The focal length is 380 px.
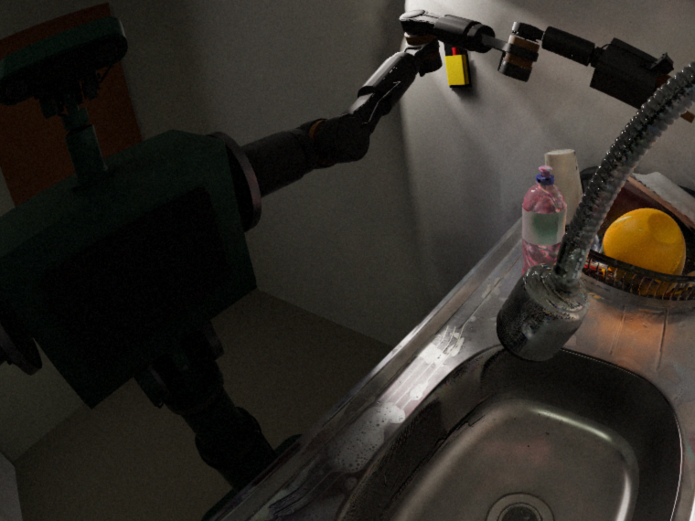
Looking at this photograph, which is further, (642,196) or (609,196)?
(642,196)

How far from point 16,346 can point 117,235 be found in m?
0.18

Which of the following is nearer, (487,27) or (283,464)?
(283,464)

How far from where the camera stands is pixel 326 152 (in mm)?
634

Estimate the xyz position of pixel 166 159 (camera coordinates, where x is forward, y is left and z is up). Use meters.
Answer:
(0.422, 0.219, 0.124)

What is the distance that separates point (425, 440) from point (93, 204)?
19.20 inches

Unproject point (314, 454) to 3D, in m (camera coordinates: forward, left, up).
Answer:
(0.400, 0.042, -0.221)

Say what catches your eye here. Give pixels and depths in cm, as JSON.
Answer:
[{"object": "stainless steel sink basin", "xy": [444, 407], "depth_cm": 46.8}, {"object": "chrome faucet", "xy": [536, 311], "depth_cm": 18.9}]

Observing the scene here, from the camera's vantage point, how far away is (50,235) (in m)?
0.32

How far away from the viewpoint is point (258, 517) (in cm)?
33.8

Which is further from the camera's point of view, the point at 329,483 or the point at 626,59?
the point at 626,59

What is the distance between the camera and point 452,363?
48.2 cm

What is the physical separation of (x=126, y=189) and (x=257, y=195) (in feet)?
0.64

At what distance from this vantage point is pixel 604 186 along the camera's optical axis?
0.15 m

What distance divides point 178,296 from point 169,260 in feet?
0.18

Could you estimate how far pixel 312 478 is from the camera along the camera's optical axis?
37.3 centimetres

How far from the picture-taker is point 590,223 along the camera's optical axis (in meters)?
0.16

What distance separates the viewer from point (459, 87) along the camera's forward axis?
0.98 m
